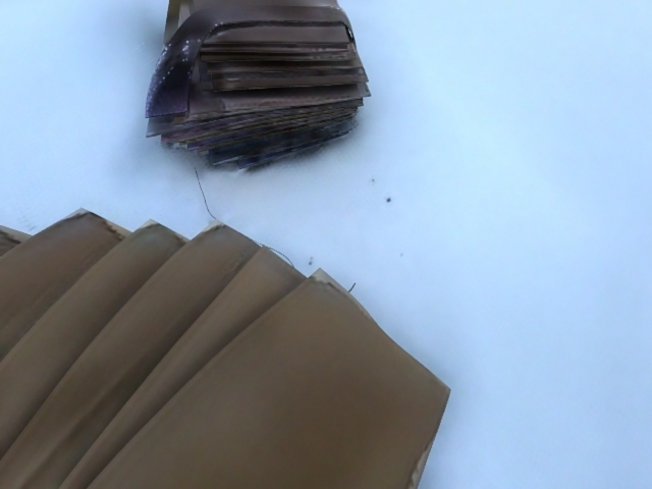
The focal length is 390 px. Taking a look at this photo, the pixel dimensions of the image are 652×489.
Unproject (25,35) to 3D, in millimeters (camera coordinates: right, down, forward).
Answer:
(-180, -126, 236)

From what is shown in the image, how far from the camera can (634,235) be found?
0.713 feet

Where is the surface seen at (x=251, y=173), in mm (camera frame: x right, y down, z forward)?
(-38, -36, 202)

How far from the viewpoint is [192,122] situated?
0.573 feet

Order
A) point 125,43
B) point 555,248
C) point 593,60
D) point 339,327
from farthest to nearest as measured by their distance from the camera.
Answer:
point 593,60, point 125,43, point 555,248, point 339,327

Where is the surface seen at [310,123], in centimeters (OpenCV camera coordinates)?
(-0.8, -6.4, 20.8)

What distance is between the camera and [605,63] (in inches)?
12.72

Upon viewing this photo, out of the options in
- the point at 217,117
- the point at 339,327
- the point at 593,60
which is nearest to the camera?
the point at 339,327

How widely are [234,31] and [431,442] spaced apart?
17.7 cm

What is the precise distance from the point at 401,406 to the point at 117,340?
0.267ft

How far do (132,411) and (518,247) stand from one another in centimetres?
18.4

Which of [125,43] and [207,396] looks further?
[125,43]

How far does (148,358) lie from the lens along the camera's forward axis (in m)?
0.105

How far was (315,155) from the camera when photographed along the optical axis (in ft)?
0.708

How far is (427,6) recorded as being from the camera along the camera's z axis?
333 mm

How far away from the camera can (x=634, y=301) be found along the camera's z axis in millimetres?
192

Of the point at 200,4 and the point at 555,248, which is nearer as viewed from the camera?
the point at 200,4

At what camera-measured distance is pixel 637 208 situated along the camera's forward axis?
0.230 metres

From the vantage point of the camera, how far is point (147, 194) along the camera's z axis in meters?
0.185

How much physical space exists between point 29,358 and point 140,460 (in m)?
0.044

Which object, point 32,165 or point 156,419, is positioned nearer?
point 156,419

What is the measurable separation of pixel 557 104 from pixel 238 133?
0.229 meters
